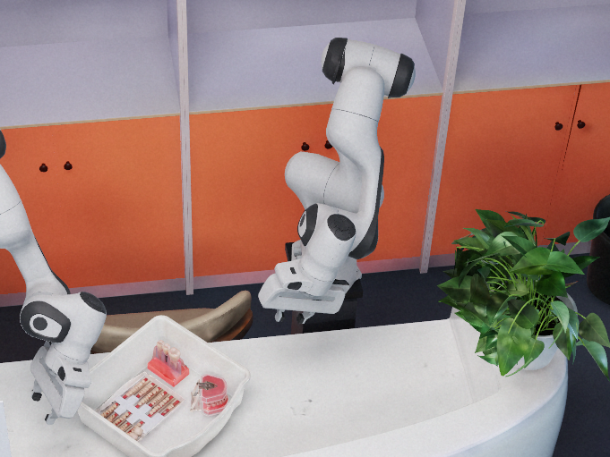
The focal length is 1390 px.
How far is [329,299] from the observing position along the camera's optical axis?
315.7cm

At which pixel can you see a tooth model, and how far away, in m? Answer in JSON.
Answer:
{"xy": [170, 372], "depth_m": 3.350}

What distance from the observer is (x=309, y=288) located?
120.98 inches

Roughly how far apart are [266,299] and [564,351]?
2.152 feet

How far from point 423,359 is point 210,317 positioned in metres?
0.544

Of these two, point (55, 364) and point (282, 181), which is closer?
point (55, 364)

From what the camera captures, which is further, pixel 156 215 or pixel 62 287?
pixel 156 215

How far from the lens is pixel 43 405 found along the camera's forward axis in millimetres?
3297

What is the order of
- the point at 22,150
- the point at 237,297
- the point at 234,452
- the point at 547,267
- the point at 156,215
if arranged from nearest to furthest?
1. the point at 547,267
2. the point at 234,452
3. the point at 237,297
4. the point at 22,150
5. the point at 156,215

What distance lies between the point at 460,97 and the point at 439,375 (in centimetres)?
112.3

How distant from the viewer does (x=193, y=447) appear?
3182 mm

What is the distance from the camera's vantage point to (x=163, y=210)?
14.310 ft

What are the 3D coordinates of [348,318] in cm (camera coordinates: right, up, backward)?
(11.5, -23.7, -364.6)

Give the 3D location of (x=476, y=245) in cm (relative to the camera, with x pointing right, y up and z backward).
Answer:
(38.3, -3.8, -310.7)

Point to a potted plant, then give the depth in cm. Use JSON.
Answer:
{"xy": [507, 309], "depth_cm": 307.8}

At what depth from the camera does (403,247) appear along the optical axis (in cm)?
465.8

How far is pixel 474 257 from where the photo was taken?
9.927 feet

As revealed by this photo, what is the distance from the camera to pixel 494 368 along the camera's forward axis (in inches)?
125.76

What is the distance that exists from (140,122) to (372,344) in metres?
1.082
